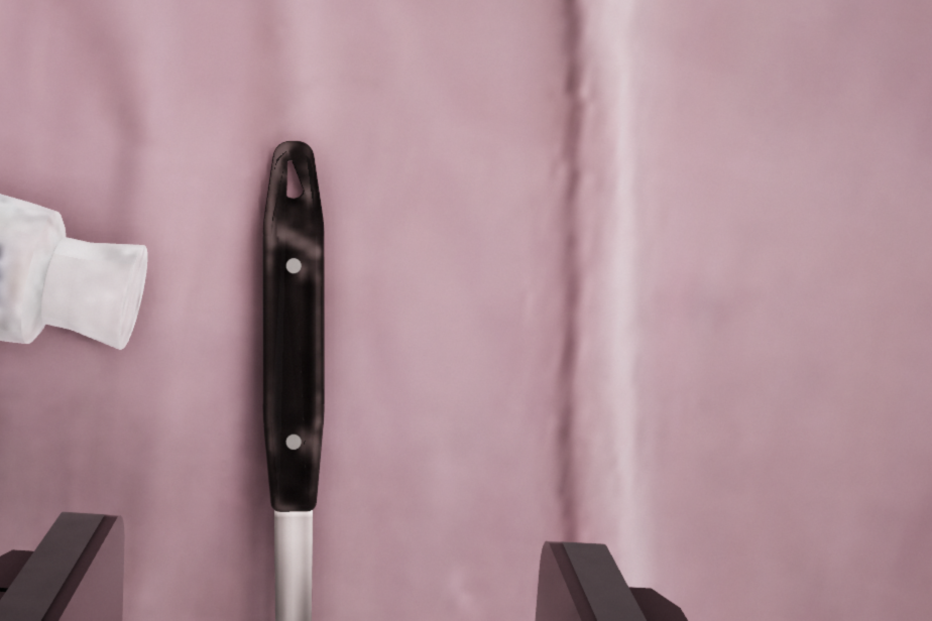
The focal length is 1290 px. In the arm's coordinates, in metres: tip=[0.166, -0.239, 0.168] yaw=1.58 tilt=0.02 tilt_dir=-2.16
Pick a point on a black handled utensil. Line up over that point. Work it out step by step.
Black handled utensil: pixel (305, 244)
Where the gripper would land: (361, 309)
Offset right in the image ≈ -0.016 m
Offset up in the image ≈ 0.017 m
Image right, in the arm's axes = (cos(yaw), sin(yaw)) = (cos(1.58), sin(1.58)) = (-0.009, 1.000)
Image up, in the arm's axes = (-sin(yaw), cos(yaw)) = (-1.000, -0.009)
Move = offset right × image right + offset up × image up = -0.016 × (-0.009, 1.000) + 0.017 × (-1.000, -0.009) = (-0.017, -0.016) m
Target = tip + move = (0.166, -0.239) + (-0.017, -0.016) = (0.149, -0.255) m
Distance to move = √((-0.017)² + (-0.016)²) = 0.023 m
Lined up before the move (within 0.02 m)? 0.023 ≥ 0.02, so no
